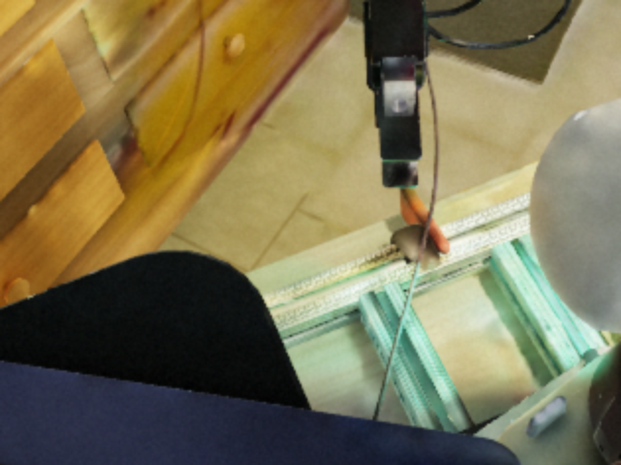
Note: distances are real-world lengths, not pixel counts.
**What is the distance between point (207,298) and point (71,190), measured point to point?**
I'd say 0.88 meters.

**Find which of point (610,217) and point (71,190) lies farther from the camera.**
The more distant is point (71,190).

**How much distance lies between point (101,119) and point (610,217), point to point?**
1.18 meters

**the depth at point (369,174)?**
Its depth is about 1.78 meters.

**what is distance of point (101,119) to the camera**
1.43 meters or so.

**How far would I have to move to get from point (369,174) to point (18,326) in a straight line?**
That's roughly 1.22 meters.

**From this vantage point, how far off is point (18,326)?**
That's 0.61 meters.

